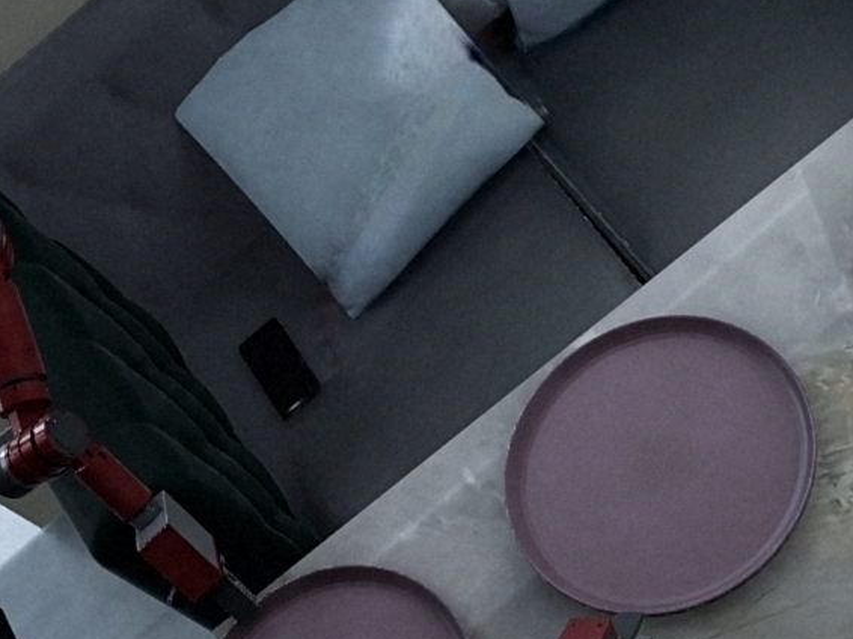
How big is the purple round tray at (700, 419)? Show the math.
Real span ≈ 35.2 cm
Opposite edges: (524, 555), (795, 375)
Span in pixels = √((795 − 524)² + (555 − 375)²) = 325 px
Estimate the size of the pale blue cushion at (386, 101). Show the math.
Real span ≈ 38.2 cm
Opposite edges: (262, 211), (465, 33)
Span in pixels = √((465 − 262)² + (211 − 33)²) = 270 px
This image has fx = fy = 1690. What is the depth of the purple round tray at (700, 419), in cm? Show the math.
Depth = focal length × real span ÷ span in pixels = 1690 × 35.2 ÷ 325 = 183.0 cm
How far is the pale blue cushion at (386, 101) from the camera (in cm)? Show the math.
Depth = focal length × real span ÷ span in pixels = 1690 × 38.2 ÷ 270 = 239.1 cm
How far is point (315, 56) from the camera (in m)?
2.342
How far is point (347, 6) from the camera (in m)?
2.352
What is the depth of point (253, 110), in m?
2.342
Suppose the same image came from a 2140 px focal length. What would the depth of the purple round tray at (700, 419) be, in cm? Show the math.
Depth = focal length × real span ÷ span in pixels = 2140 × 35.2 ÷ 325 = 231.8 cm
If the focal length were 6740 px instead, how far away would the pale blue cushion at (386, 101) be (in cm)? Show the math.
Depth = focal length × real span ÷ span in pixels = 6740 × 38.2 ÷ 270 = 953.6 cm
